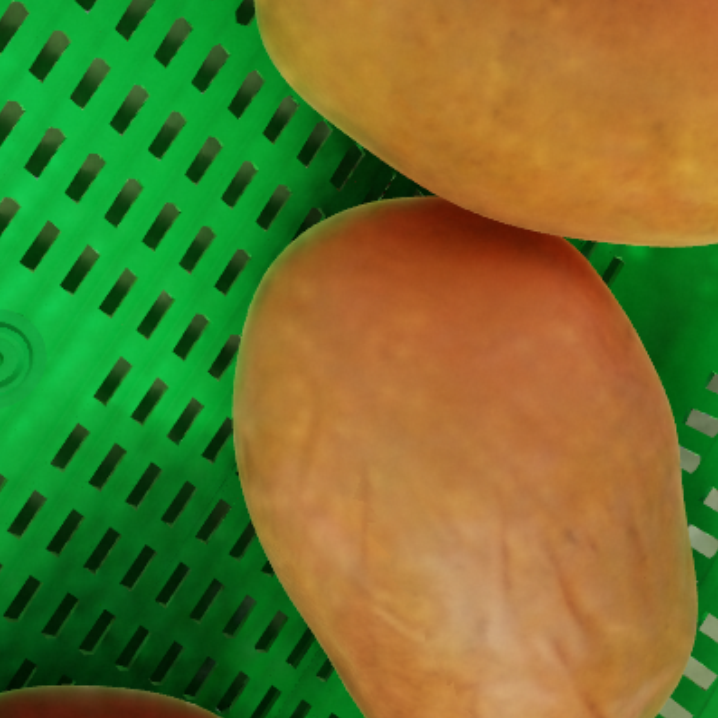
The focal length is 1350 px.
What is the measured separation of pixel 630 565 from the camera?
0.182 m

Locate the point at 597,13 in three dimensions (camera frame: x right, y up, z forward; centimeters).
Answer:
(2.7, 3.9, 15.0)

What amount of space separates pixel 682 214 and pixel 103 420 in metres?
0.093

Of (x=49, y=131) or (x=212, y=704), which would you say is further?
(x=212, y=704)

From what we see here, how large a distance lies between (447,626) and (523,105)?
0.225 ft

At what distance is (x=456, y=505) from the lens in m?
0.173

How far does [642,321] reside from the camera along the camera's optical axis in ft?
0.799

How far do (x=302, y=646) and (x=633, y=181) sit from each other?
4.44 inches

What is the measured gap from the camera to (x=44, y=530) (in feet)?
0.684

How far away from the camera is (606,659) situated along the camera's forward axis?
0.603 feet

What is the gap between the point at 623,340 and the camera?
7.37 inches

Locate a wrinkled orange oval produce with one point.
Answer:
(503,416)

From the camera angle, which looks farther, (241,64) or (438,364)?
(241,64)

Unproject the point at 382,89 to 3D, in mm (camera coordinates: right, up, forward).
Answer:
(3, 33, 163)

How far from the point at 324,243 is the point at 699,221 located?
50 millimetres

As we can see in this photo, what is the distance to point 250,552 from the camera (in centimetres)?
22.3

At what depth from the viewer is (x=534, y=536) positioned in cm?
17.5

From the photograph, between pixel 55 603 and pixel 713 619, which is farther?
pixel 713 619
